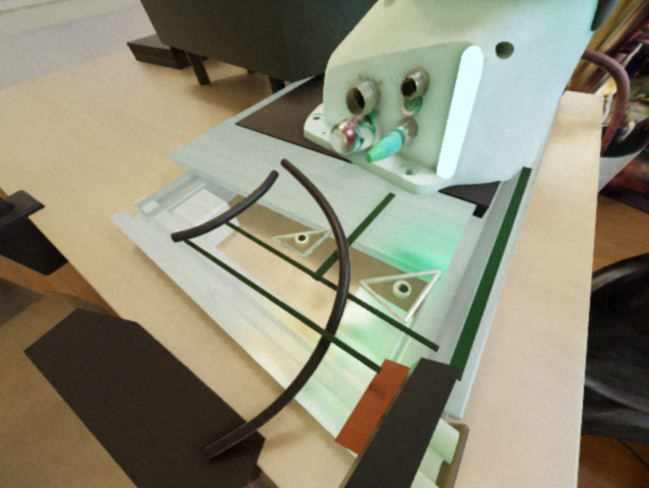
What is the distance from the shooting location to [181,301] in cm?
19.7

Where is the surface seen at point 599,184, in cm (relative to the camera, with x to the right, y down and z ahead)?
(123.7, -24.8, 99.1)

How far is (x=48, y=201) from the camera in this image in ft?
1.021

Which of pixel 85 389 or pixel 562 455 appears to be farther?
pixel 85 389

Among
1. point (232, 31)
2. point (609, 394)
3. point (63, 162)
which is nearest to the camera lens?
point (232, 31)

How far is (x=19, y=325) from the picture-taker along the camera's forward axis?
52.5 cm

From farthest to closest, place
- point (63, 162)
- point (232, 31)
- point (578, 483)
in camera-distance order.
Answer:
1. point (578, 483)
2. point (63, 162)
3. point (232, 31)

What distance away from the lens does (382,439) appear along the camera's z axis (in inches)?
2.99

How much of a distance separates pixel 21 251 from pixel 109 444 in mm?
312

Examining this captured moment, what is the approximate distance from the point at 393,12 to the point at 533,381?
25.5 centimetres

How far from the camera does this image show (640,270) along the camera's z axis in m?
0.532

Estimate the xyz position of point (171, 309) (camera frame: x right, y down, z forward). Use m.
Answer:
(-0.126, 0.058, 0.193)

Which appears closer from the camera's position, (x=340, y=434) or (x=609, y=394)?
(x=340, y=434)

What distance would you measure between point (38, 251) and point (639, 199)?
213.1 cm

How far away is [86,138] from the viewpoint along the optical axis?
41.9cm

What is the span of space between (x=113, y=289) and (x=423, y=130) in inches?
11.69

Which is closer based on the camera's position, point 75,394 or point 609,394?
point 75,394

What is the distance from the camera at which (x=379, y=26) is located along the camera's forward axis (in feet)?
0.561

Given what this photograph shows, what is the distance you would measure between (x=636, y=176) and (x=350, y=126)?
176.1cm

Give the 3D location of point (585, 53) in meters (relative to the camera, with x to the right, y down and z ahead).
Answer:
(0.302, -0.214, 0.269)

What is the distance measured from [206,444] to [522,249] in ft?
0.913

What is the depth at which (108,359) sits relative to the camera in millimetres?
168

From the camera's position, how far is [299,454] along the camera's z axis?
122 mm
